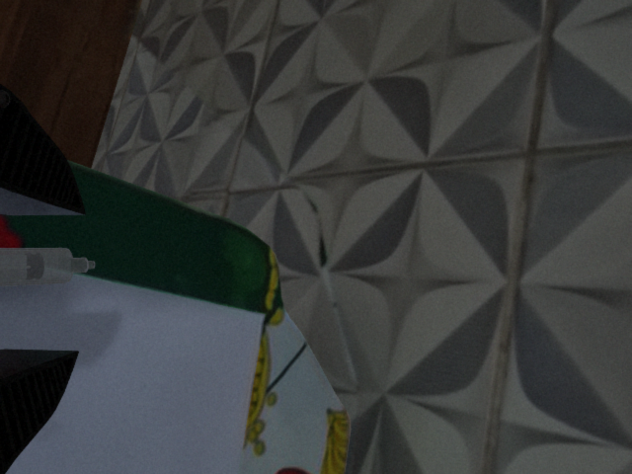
Question: Give the depth of the syringe @ (51, 273) relative to the camera.
Answer: About 26.6 centimetres

Question: In this picture, how far from the camera is point (16, 473)?
Answer: About 27.0 centimetres

Question: What distance separates point (82, 310) from the camera?
Answer: About 29.3 centimetres

Question: Seen from the camera, which is farther off, point (5, 420) or point (63, 401)?
Answer: Point (63, 401)

